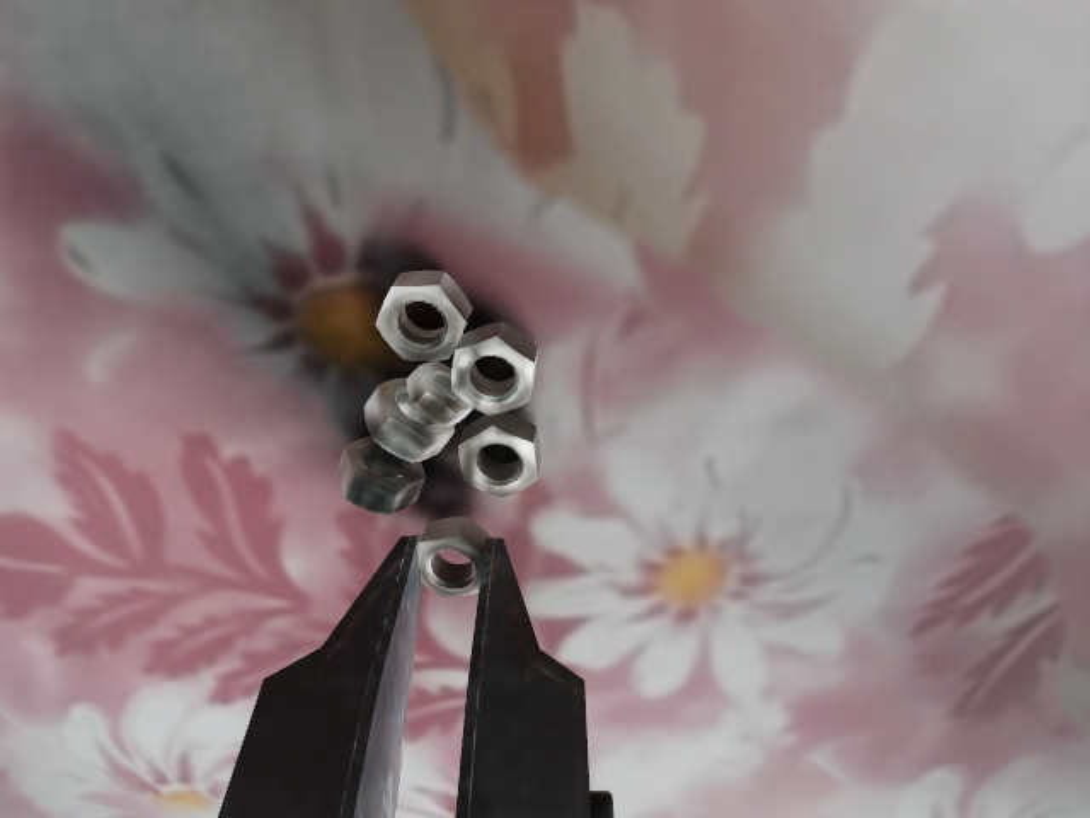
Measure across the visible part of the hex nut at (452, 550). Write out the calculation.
Real size ≈ 1.2 cm
Opposite edges: (443, 596), (459, 516)
Size in pixels = √((459 − 443)² + (596 − 516)²) = 82 px
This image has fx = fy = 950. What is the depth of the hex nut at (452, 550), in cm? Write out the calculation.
Depth = focal length × real size ÷ size in pixels = 950 × 1.2 ÷ 82 = 13.9 cm
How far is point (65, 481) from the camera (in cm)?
14.5
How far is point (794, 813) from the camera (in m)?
0.166
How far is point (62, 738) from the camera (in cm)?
17.7
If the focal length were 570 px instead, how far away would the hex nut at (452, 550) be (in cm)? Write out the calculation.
Depth = focal length × real size ÷ size in pixels = 570 × 1.2 ÷ 82 = 8.3 cm
